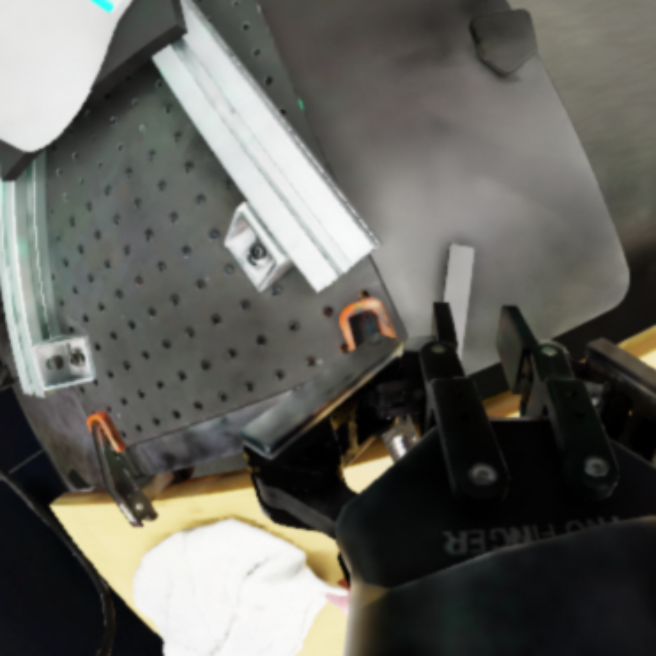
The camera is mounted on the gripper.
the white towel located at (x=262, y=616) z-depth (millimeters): 370
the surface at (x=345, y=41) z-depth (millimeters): 210
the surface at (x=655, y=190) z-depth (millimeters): 740
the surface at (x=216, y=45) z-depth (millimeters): 181
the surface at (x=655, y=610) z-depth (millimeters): 24
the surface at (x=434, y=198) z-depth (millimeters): 224
